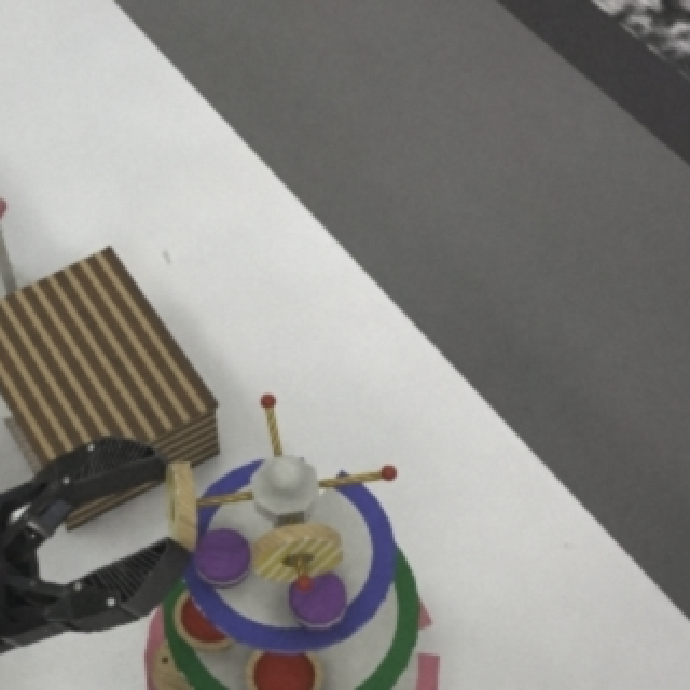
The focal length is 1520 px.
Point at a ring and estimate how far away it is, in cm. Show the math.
Pixel: (177, 516)
Endpoints: (177, 463), (184, 547)
Size in pixels = sqrt((184 - 177)^2 + (547 - 463)^2) = 84 px
Real size ≈ 5.0 cm
Depth = focal length * real size / size in pixels = 1520 * 5.0 / 84 = 90.5 cm
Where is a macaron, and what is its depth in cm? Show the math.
Pixel: (231, 561)
Endpoints: (223, 528), (223, 588)
Size in pixels = 588 - 528 = 60 px
Real size ≈ 3.9 cm
Depth = focal length * real size / size in pixels = 1520 * 3.9 / 60 = 98.8 cm
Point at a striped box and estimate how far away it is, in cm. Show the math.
Pixel: (59, 371)
Endpoints: (8, 426), (176, 342)
Size in pixels = sqrt((176 - 8)^2 + (426 - 342)^2) = 188 px
Real size ≈ 16.0 cm
Depth = focal length * real size / size in pixels = 1520 * 16.0 / 188 = 129.4 cm
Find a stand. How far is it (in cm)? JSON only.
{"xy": [277, 499], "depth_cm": 91.6}
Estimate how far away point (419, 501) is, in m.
1.283
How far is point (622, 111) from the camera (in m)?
2.483
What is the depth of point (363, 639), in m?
1.051
